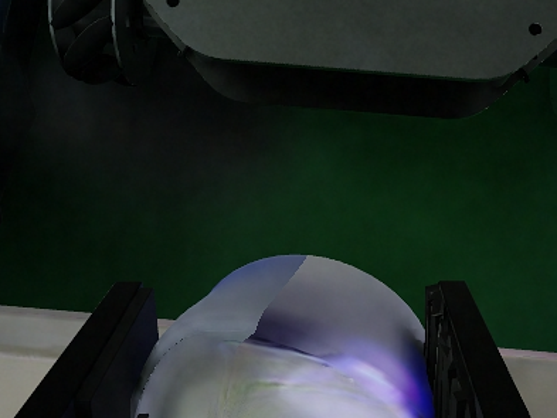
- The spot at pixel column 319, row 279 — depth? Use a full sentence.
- The distance between the lens and the spot at pixel column 319, row 279 is 162 millimeters.
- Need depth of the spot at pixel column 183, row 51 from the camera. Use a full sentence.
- The picture puts the spot at pixel column 183, row 51 at a depth of 800 millimeters.
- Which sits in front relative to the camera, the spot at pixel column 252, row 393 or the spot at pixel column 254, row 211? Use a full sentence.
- In the depth comparison of the spot at pixel column 252, row 393 and the spot at pixel column 254, row 211, the closer one is the spot at pixel column 252, row 393.
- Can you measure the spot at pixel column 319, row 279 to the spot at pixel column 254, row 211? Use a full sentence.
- The spot at pixel column 319, row 279 and the spot at pixel column 254, row 211 sit about 785 millimeters from each other.
